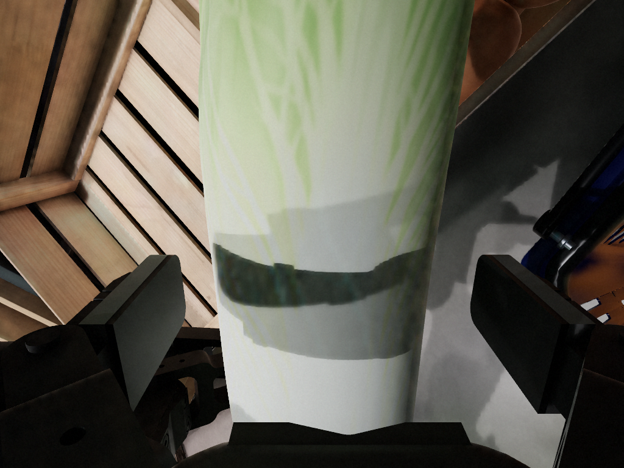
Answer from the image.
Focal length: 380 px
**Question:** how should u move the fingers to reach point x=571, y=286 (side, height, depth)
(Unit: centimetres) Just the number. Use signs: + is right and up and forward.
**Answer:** (21.9, -10.2, 18.5)

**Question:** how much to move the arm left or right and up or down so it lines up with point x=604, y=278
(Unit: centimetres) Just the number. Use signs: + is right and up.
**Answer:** (30.0, -12.6)

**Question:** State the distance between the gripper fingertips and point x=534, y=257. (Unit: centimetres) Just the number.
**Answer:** 26.1

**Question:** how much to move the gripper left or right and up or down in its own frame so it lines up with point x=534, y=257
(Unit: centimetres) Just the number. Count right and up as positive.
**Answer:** (17.7, -7.2)

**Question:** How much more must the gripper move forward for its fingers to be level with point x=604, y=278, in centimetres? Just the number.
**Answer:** 24.8

